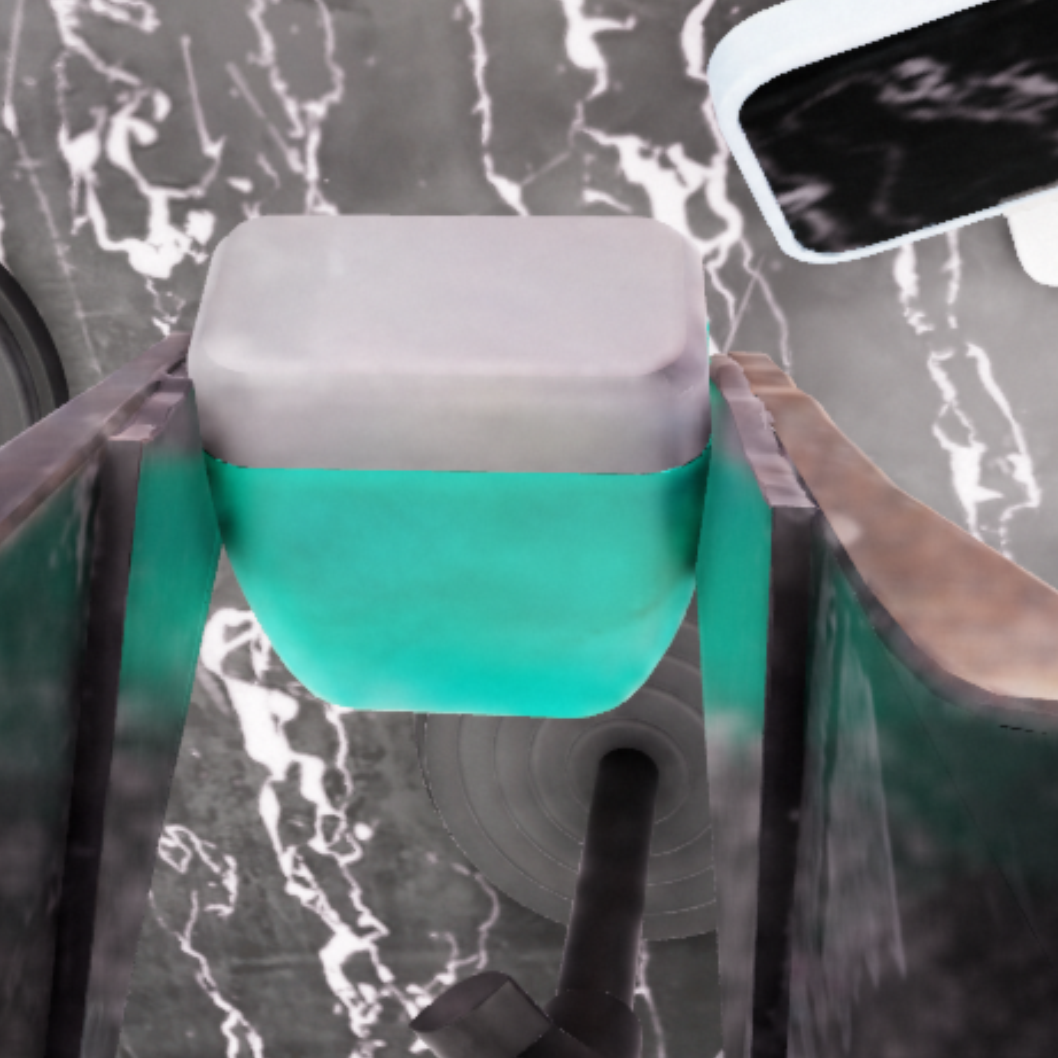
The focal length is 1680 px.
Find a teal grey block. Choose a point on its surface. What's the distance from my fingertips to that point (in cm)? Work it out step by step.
Where the fingertips would meet: pixel (463, 320), depth ≈ 14.7 cm
Teal grey block: pixel (425, 508), depth ≈ 14.2 cm
Ahead = object depth - fingertip depth = 14.2 - 14.7 = -0.5 cm
Right of the fingertips ≈ -0.3 cm
Down from the fingertips ≈ 1.6 cm
Total distance = √(ahead² + right² + down²) = √((-0.5)² + (-0.3)² + 1.6²) = 1.7 cm
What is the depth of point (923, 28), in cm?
26.5
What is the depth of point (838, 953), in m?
0.097
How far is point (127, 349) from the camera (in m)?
0.430
